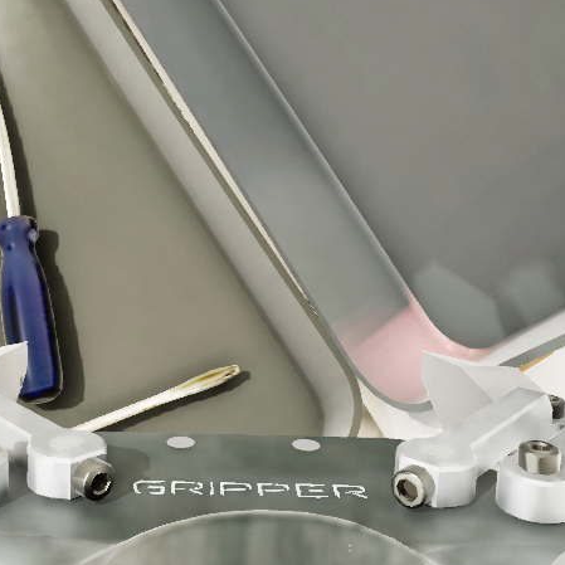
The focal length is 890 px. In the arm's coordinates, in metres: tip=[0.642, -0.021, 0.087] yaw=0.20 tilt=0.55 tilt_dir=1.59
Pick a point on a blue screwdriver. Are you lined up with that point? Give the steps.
Blue screwdriver: pixel (22, 293)
Where the gripper would land: (166, 424)
Error right in the image ≈ -0.063 m
Error up in the image ≈ 0.047 m
Image right, in the arm's axes = (cos(yaw), sin(yaw)) = (cos(0.20), sin(0.20)) = (0.980, 0.199)
Image up, in the arm's axes = (-sin(yaw), cos(yaw)) = (-0.199, 0.980)
Move = error right · image right + error up · image up = -0.063 · (0.980, 0.199) + 0.047 · (-0.199, 0.980) = (-0.071, 0.034) m
Goal = tip + move = (0.642, -0.021) + (-0.071, 0.034) = (0.571, 0.013) m
Length of the move = √((-0.071)² + 0.034²) = 0.079 m
Lined up (within 0.02 m)? 0.079 ≥ 0.02, so no
